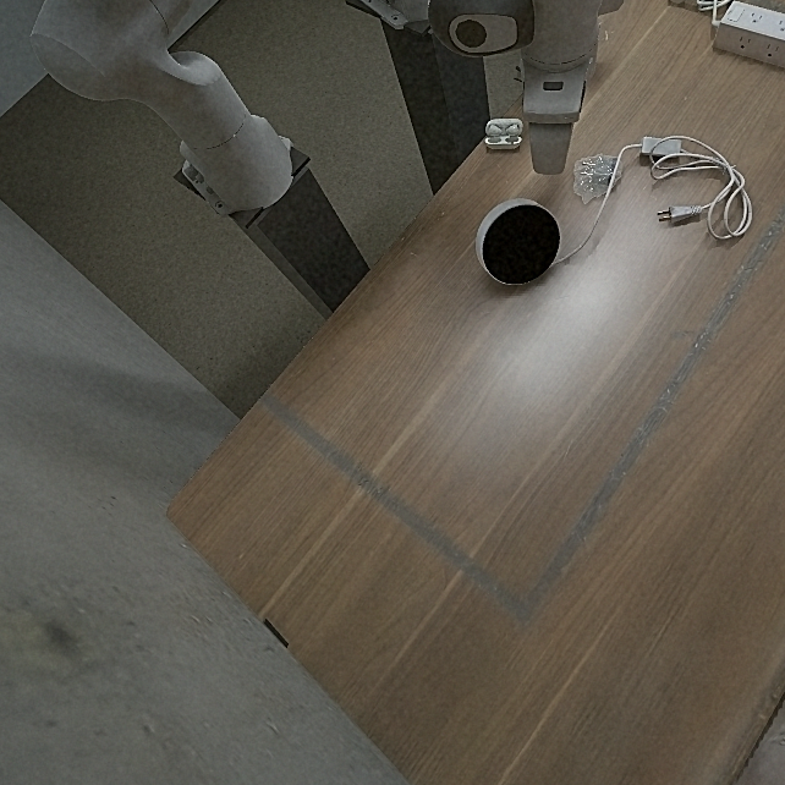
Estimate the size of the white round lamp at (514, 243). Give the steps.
Actual span ~ 11.8 cm
Opposite edges: (487, 271), (548, 210)
Span in the image = sqrt((548 - 487)**2 + (271 - 210)**2) = 86 px
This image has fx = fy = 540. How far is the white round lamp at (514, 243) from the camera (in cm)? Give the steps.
Depth = focal length * actual span / span in the image = 540 * 11.8 / 86 = 74.1 cm
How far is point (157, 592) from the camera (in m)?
0.595
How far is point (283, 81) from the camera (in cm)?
227.9
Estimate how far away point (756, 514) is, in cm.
65.4
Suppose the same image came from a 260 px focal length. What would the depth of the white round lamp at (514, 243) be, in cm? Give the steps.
Depth = focal length * actual span / span in the image = 260 * 11.8 / 86 = 35.7 cm
